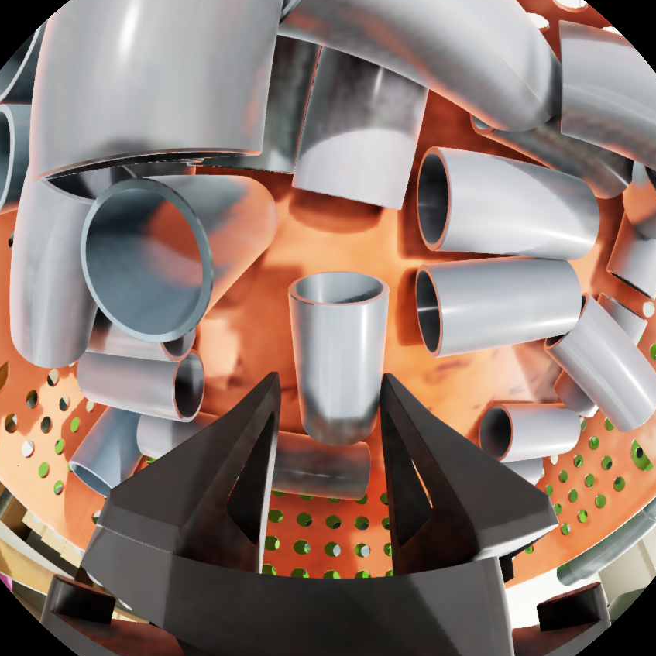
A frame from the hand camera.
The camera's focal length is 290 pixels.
Operator: please estimate depth for the grey short pipe at column 352, row 321
(Unit: centimetres)
Robot: 7 cm.
Operator: please estimate depth for point column 409, row 481
(Unit: centimetres)
Robot: 8 cm.
Operator: please estimate depth for point column 140, row 351
(Unit: centimetres)
Robot: 8 cm.
Operator: please estimate depth for point column 596, row 457
(Unit: centimetres)
Robot: 9 cm.
Operator: please estimate depth for point column 259, row 558
(Unit: centimetres)
Robot: 7 cm.
Operator: please estimate depth for point column 623, row 239
(Unit: centimetres)
Robot: 7 cm.
Operator: please estimate depth for point column 199, row 435
(Unit: centimetres)
Robot: 6 cm.
Operator: Point column 439, row 386 is how far from the camera in centimetres?
Robot: 12 cm.
